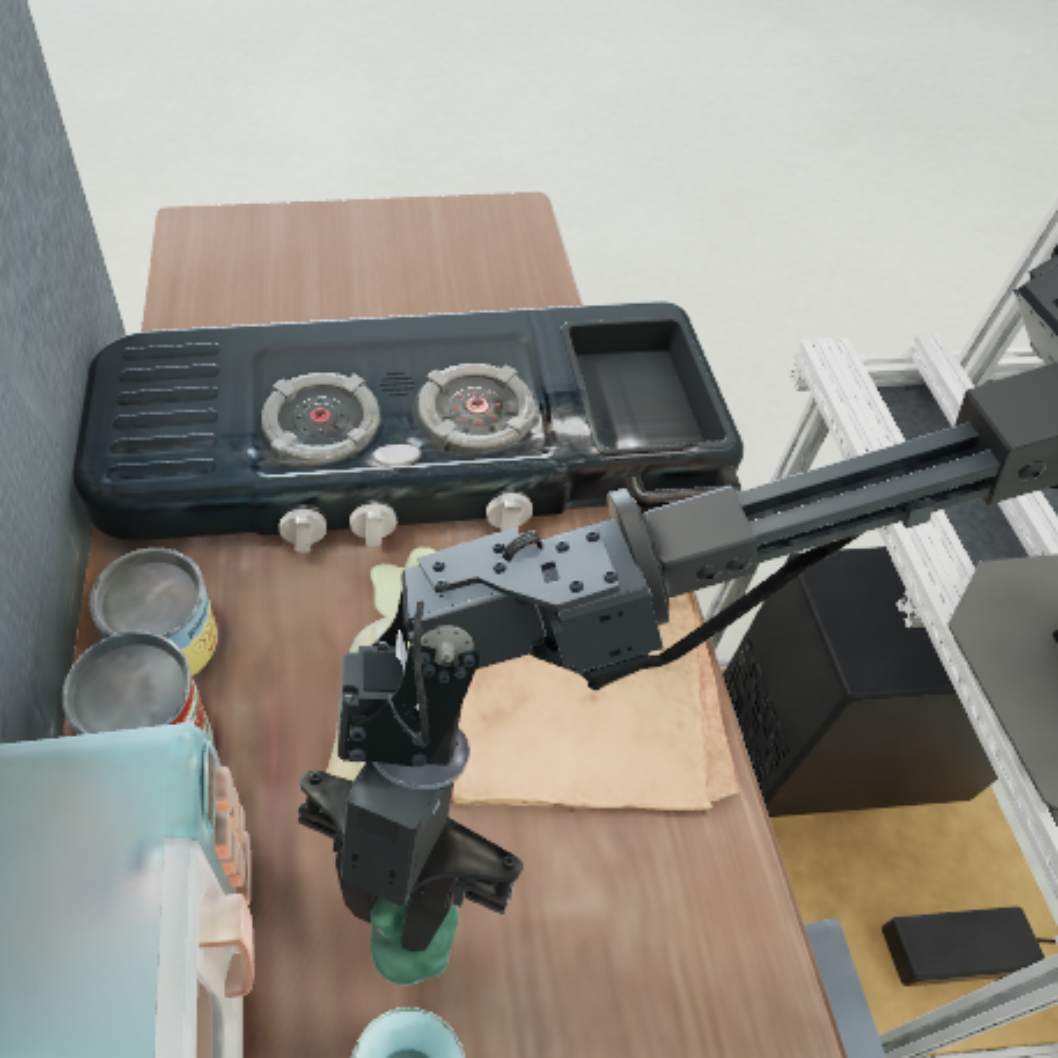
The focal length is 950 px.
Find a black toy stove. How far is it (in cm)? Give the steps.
Position in the image: (603, 371)
Endpoints: (76, 450), (728, 412)
Apparent span = √((728 - 76)² + (450 - 412)²) = 653 px
Real span ≈ 46.5 cm
Depth = focal length × real span / apparent span = 950 × 46.5 / 653 = 67.6 cm
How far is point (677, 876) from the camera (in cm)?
52.3
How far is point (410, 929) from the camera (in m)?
0.42
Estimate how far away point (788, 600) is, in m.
0.94
